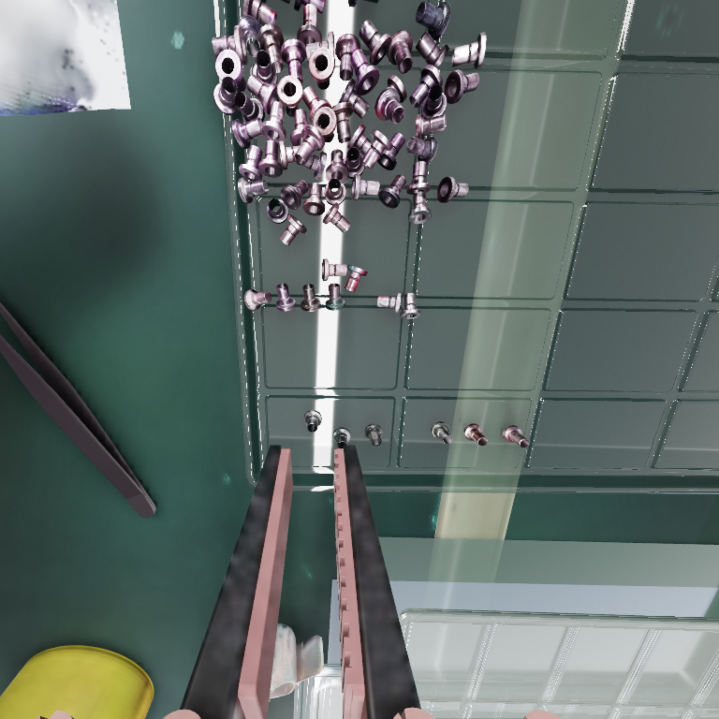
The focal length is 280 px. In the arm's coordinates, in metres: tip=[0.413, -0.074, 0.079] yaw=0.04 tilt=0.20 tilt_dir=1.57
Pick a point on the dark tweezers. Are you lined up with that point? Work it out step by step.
Dark tweezers: at (73, 424)
Going straight down, the gripper lands at: (315, 413)
Gap right in the picture ≈ -0.119 m
Gap up in the picture ≈ -0.003 m
Picture right, in the arm's axes = (cos(yaw), sin(yaw)) = (cos(0.04), sin(0.04)) = (0.999, 0.040)
Picture up, in the arm's axes = (-sin(yaw), cos(yaw)) = (-0.040, 0.999)
Move = gap right × picture right + gap up × picture up = -0.119 × (0.999, 0.040) + (-0.003) × (-0.040, 0.999) = (-0.119, -0.008) m
Goal = tip + move = (0.413, -0.074) + (-0.119, -0.008) = (0.294, -0.082) m
Length of the move = √((-0.119)² + (-0.008)²) = 0.119 m
Lined up (within 0.02 m)? 0.119 ≥ 0.02, so no
